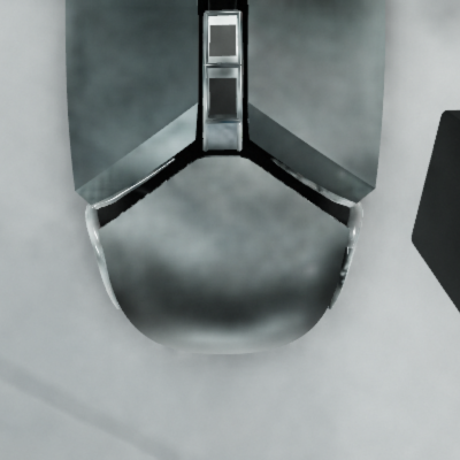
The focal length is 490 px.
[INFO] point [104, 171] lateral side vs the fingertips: left
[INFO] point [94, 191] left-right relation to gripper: left
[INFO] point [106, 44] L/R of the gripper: left
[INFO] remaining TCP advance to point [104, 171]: 0.02 meters
